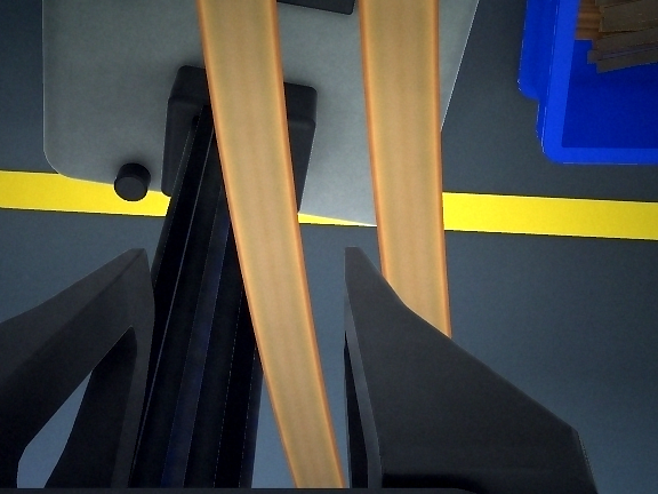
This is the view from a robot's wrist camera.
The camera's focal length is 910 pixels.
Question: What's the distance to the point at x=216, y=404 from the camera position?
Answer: 64.5 cm

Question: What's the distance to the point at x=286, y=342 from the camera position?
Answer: 27.2 cm

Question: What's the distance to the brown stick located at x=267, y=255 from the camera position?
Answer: 25.0 cm

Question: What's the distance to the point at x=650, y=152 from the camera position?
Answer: 106.0 cm

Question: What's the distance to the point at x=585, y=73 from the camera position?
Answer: 122.2 cm

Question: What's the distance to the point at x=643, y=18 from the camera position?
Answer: 108.1 cm

